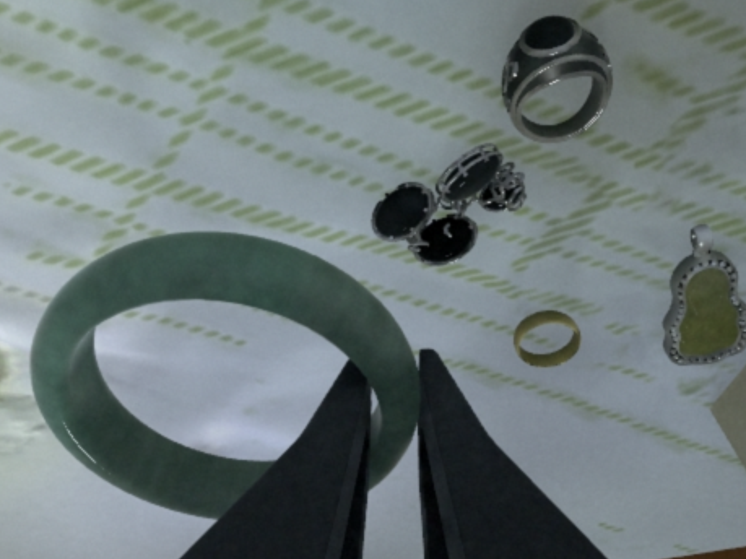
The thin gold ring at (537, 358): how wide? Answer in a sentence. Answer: The thin gold ring at (537, 358) has a width of 0.9 in.
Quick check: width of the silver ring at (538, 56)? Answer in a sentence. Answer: The silver ring at (538, 56) is roughly 1.1 in across.
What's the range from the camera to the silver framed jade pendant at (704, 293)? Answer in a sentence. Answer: The picture puts the silver framed jade pendant at (704, 293) at a depth of 6.5 in.
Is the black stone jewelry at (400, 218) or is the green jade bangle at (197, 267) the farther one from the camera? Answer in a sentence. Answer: Of the black stone jewelry at (400, 218) and the green jade bangle at (197, 267), the camera is farther from the black stone jewelry.
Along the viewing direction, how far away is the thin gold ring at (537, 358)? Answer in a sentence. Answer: In this image, the depth of the thin gold ring at (537, 358) is roughly 7.3 in.
